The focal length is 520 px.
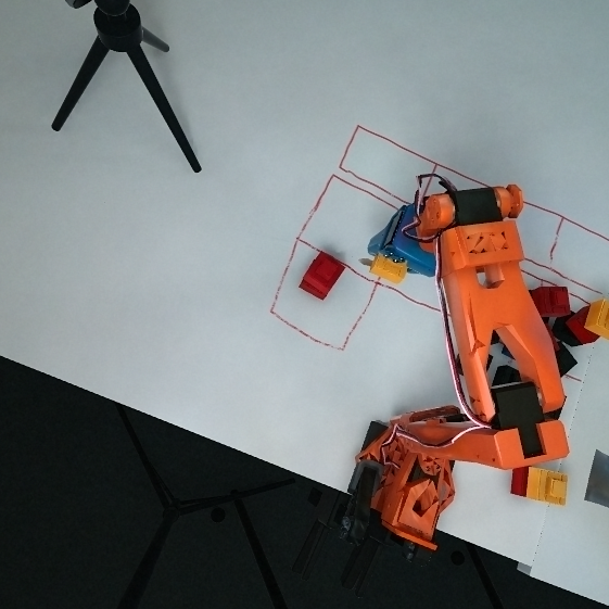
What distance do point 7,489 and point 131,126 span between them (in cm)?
96.1

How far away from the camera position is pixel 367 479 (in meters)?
0.53

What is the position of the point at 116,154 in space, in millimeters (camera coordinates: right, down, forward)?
(-215, -172, 589)

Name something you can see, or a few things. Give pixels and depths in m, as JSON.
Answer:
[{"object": "red block", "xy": [558, 302], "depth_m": 0.573}, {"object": "yellow block", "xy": [537, 486], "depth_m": 0.537}]

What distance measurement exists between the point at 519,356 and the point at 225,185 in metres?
0.39

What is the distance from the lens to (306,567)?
58.9cm

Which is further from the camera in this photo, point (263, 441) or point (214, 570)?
point (214, 570)

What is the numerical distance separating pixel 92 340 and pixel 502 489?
47.6 centimetres

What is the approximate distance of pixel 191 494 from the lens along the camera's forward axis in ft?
4.01

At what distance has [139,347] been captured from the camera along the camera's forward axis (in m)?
0.55

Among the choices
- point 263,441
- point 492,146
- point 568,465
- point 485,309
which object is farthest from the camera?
point 492,146

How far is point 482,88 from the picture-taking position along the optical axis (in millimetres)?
693

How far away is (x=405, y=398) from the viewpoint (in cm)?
58.5

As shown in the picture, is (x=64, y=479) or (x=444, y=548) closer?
(x=64, y=479)

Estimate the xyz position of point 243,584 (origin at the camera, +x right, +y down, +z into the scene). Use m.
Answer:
(-0.141, 0.647, 1.202)

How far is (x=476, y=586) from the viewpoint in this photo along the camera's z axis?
4.225ft

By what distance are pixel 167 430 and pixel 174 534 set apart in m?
0.23

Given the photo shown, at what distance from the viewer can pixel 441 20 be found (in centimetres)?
70.5
